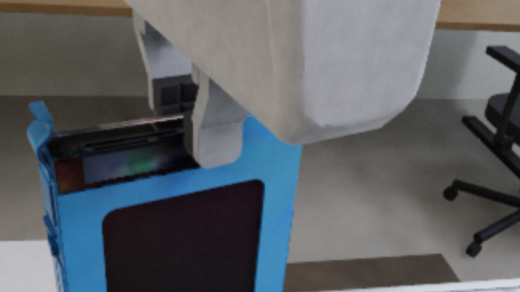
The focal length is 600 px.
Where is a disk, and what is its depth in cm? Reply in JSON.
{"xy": [160, 232], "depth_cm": 24.9}
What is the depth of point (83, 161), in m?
0.21
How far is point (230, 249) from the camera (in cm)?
27.6
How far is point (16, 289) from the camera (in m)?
0.73
